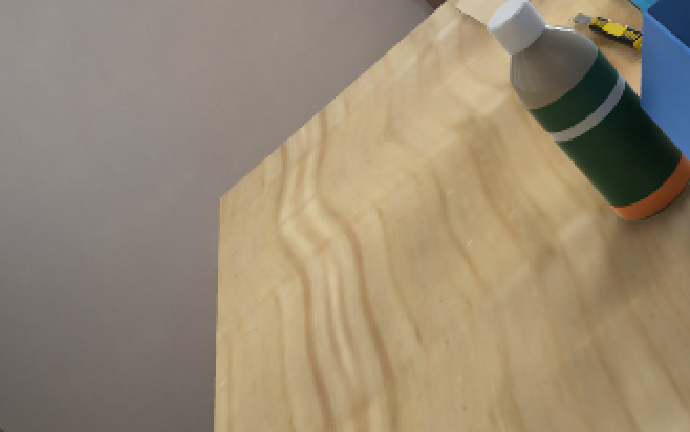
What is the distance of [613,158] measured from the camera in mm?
691

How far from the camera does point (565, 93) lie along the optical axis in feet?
2.216

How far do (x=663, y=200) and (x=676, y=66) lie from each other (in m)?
0.101

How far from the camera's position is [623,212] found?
71.5 cm

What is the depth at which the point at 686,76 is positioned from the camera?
606 millimetres

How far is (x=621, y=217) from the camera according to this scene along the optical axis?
2.369 feet

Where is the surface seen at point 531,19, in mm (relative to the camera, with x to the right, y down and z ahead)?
(90, -95, 674)

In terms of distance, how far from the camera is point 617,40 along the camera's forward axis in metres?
0.888

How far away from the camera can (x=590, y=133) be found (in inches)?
26.97

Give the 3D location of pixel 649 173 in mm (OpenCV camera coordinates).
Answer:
(152, -21, 695)

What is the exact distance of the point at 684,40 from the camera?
61.1cm

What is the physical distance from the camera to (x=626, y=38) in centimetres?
87.3

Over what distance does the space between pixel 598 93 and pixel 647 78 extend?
24 millimetres

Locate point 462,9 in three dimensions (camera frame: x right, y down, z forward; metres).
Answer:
(0.098, -0.172, 1.161)
